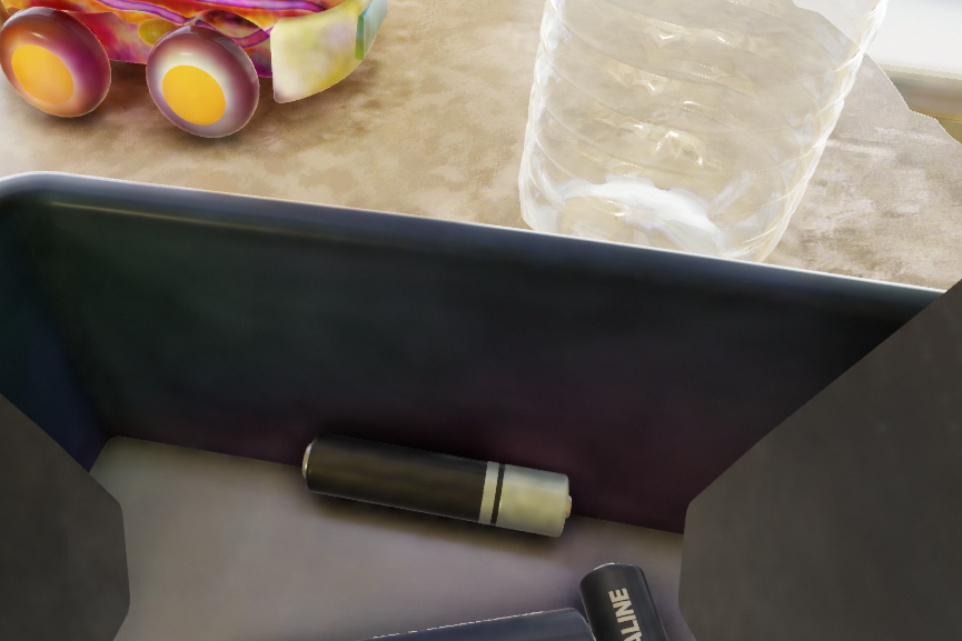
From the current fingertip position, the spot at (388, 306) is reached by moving 0.1 inches left, 0.6 inches up and 2.0 inches forward.
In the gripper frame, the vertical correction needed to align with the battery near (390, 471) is 0.5 inches down.
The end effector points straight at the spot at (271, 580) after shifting 0.8 inches left and 1.1 inches down.
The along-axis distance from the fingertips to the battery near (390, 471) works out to 2.0 inches.
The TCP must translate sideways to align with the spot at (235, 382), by 1.1 inches left.
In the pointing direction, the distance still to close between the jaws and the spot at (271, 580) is 1.7 inches.
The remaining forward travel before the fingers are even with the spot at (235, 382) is 2.3 inches.
